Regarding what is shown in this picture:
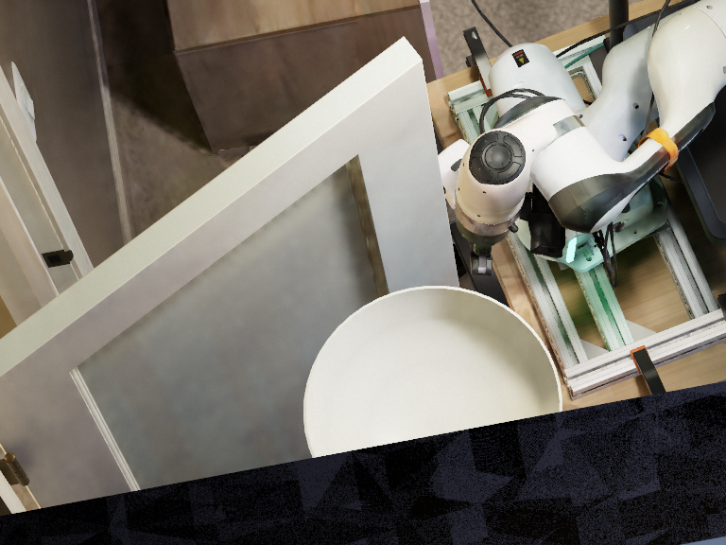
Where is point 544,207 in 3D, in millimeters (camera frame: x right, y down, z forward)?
(233, -83, 4254)

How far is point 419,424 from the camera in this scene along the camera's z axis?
3720 mm

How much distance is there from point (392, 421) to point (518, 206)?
56.4 centimetres

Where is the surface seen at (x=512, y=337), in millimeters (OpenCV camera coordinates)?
(166, 72, 3685)

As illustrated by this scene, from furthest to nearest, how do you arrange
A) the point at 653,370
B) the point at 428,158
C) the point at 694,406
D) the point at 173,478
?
the point at 653,370, the point at 173,478, the point at 428,158, the point at 694,406

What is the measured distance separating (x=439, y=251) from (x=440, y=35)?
5.789 feet

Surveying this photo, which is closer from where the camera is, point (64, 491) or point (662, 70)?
point (64, 491)

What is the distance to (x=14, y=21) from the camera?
461.4cm

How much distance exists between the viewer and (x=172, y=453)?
402.5cm

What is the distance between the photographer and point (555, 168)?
4129mm

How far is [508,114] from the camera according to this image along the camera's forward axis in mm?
4164

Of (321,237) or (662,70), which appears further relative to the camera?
(662,70)

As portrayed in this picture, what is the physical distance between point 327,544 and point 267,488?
0.218m

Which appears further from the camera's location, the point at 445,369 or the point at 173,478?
the point at 173,478

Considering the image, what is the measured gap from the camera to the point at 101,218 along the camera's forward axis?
533.3 centimetres

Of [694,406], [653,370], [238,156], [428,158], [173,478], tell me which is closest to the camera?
[694,406]

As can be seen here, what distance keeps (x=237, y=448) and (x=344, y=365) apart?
498 millimetres

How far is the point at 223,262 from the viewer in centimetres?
365.2

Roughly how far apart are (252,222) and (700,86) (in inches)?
33.21

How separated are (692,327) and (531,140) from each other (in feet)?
2.481

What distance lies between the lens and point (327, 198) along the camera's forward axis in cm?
370.6

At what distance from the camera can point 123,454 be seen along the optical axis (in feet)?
12.846

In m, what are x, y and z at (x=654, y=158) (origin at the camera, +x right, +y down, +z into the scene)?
(0.365, -0.143, 4.162)
